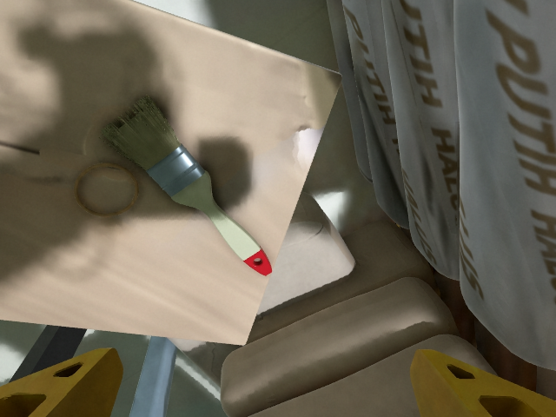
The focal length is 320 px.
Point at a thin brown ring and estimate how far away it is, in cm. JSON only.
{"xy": [84, 173], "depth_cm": 25.6}
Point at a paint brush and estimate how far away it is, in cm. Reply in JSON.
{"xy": [194, 182], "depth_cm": 26.5}
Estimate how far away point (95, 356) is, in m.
0.094
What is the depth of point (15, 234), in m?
0.274
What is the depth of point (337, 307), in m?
0.498
